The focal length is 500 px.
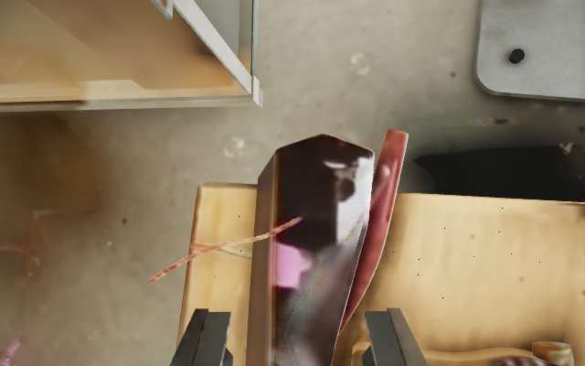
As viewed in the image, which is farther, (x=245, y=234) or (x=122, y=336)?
(x=122, y=336)

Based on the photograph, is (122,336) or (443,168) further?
(122,336)

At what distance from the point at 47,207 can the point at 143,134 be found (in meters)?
0.174

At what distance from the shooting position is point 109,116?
71.9 centimetres

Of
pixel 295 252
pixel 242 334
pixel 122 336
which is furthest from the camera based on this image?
pixel 122 336

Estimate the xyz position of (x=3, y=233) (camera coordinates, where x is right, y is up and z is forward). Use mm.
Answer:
(-421, -74, 726)

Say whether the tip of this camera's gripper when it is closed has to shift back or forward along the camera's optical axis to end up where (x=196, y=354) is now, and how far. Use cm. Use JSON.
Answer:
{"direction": "back", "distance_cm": 2.6}

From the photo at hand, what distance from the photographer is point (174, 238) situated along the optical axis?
2.252 ft

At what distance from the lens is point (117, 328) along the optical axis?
686 millimetres

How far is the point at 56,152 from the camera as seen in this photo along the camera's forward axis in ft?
2.382

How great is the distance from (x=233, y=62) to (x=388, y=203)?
37.9 centimetres

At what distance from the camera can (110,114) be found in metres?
0.719

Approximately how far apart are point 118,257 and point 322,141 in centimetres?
56.7

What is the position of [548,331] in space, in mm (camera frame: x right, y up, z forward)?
(103, -60, 200)

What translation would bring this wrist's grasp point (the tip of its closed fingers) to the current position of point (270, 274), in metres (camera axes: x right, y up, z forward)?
(-0.011, 0.015, 0.028)

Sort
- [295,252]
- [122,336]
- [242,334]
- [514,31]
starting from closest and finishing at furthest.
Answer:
1. [295,252]
2. [242,334]
3. [514,31]
4. [122,336]

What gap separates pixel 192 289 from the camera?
0.224 meters

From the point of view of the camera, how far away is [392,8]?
672 millimetres

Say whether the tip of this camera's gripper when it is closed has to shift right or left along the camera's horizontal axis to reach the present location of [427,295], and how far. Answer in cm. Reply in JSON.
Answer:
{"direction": "right", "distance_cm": 5.5}

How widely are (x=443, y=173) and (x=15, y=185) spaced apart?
0.605 metres

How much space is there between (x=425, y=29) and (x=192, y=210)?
1.301 feet

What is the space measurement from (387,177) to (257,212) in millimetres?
59

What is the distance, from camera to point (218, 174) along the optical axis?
27.00 inches

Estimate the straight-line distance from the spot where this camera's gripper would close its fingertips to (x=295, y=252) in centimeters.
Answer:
3.5

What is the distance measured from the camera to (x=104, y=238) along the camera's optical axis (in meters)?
0.702

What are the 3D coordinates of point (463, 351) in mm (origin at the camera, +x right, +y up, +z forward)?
(70, -69, 204)

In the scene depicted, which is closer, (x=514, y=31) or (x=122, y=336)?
(x=514, y=31)
